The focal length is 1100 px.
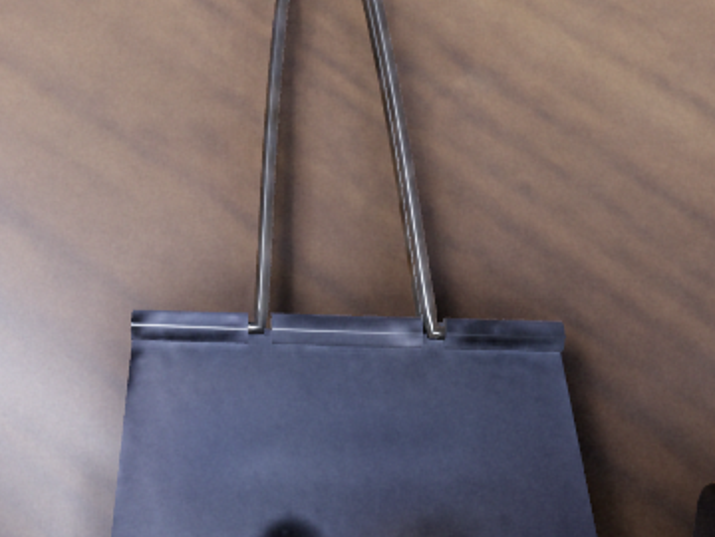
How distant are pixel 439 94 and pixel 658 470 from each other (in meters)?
0.055

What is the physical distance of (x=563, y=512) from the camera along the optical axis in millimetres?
120

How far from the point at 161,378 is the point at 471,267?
0.143 feet

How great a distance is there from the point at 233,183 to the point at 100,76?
0.023 metres

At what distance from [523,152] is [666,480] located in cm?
4.5

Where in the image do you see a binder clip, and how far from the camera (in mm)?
[412,500], 119 mm

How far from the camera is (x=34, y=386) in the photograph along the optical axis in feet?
0.447

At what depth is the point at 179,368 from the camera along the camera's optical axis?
126 millimetres

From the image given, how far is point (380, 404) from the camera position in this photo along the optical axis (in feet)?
0.414

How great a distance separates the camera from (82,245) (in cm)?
14.0

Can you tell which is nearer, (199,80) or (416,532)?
(416,532)

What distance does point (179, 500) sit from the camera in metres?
0.116

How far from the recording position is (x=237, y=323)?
5.02 inches

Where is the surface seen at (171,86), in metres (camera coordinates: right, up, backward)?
(-0.025, 0.024, -0.145)

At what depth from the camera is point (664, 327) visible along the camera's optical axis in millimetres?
146

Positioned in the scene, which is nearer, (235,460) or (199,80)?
(235,460)

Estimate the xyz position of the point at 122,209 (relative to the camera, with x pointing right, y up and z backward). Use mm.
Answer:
(-31, 8, -141)
